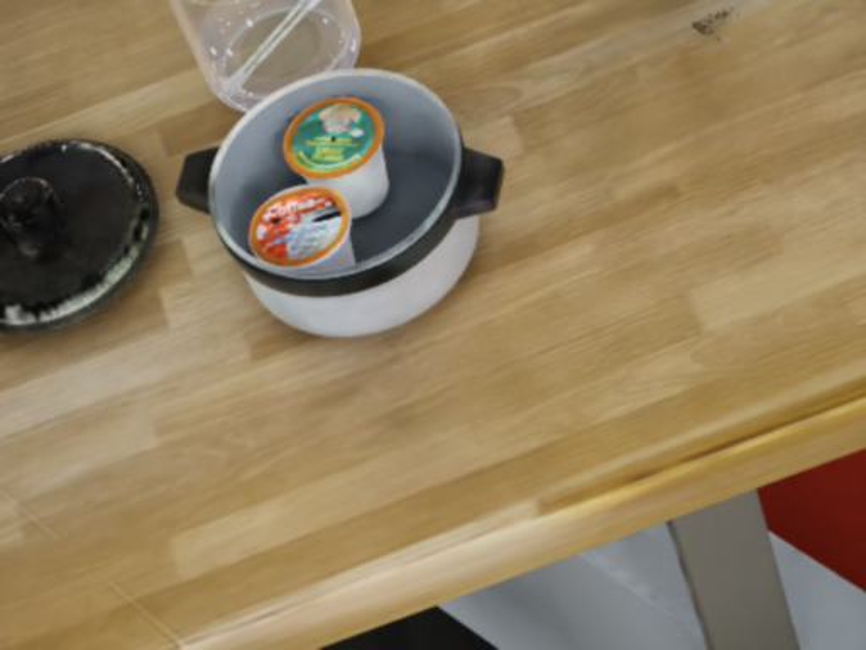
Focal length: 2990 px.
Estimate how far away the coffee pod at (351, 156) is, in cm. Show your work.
Actual size ≈ 5.7 cm
Opposite edges: (305, 110), (387, 191)
Size in pixels = sqrt((387 - 305)^2 + (191 - 110)^2) = 115 px
Distance from the camera = focal length * actual size / size in pixels = 2990 * 5.7 / 115 = 148.2 cm
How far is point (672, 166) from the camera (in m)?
1.467
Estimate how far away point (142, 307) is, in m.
1.493
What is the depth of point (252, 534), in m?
1.399
